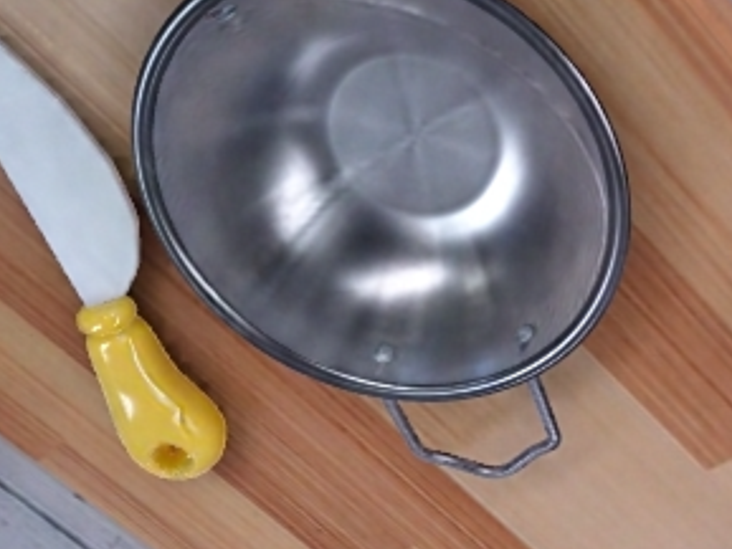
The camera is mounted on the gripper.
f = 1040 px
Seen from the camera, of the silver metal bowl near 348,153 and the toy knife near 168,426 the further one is the toy knife.
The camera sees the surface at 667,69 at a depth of 20 centimeters.
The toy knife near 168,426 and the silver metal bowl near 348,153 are 9 centimeters apart.
